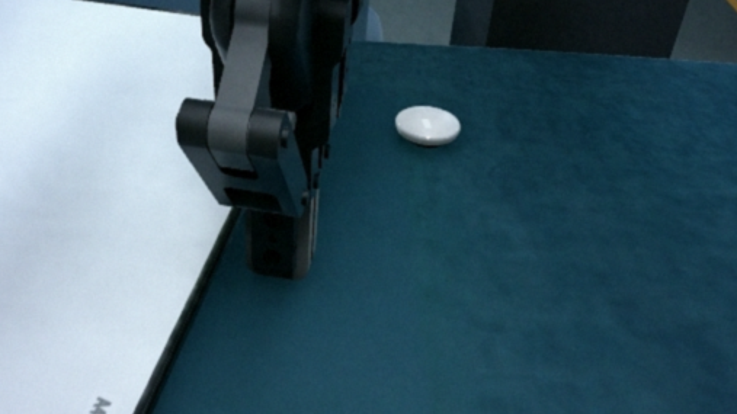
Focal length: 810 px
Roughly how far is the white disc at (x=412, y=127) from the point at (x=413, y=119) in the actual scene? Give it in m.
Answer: I get 0.005 metres.
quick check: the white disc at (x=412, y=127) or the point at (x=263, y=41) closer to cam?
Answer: Going with the point at (x=263, y=41).
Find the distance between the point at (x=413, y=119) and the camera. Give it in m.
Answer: Around 0.361 metres.
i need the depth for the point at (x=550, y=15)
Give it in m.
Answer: Somewhere near 0.580 metres.
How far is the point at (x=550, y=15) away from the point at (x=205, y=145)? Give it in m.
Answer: Roughly 0.443 metres in a straight line.
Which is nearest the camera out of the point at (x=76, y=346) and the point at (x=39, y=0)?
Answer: The closer one is the point at (x=76, y=346).
